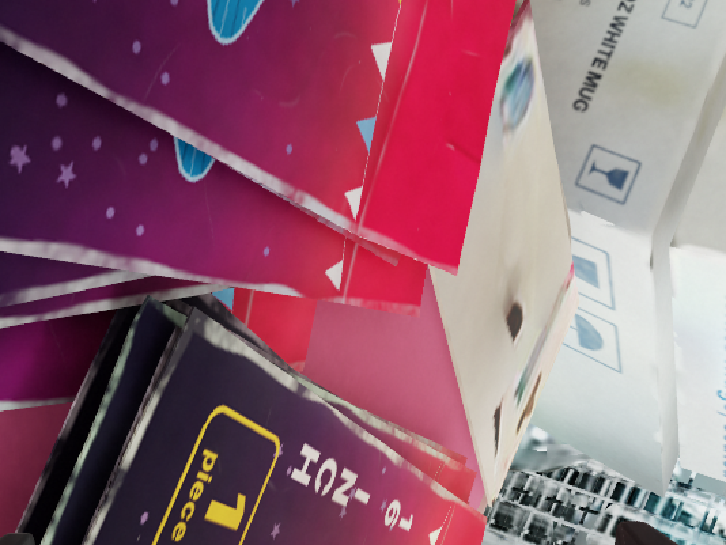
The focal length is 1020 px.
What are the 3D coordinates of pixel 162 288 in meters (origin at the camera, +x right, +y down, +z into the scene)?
(-0.042, 0.003, 0.212)

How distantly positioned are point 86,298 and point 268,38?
6.3 centimetres

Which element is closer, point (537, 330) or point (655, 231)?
point (537, 330)

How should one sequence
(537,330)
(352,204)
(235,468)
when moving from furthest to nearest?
(537,330) > (352,204) > (235,468)

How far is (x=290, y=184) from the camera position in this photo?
225 millimetres

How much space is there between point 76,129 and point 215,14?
36mm

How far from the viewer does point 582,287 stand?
82.0 cm

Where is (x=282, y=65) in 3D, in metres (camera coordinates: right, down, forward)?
(-0.017, -0.043, 0.211)

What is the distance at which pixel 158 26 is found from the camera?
17.5 cm

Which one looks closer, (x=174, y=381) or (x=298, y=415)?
(x=174, y=381)

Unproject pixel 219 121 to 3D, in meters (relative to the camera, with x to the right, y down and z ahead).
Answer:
(-0.028, -0.029, 0.196)

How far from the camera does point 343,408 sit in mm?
283

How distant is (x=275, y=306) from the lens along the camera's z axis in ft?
0.910

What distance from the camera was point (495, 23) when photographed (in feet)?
0.948

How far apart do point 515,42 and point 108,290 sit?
0.756ft

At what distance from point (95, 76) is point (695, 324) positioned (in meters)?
0.659

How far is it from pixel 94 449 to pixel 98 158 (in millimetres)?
56

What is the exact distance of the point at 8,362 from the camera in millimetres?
193

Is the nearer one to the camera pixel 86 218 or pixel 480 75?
pixel 86 218

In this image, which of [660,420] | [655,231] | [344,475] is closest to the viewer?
[344,475]

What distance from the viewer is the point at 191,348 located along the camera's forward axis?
0.202m

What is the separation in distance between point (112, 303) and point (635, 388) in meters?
0.752

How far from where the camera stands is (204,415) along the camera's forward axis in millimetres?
211
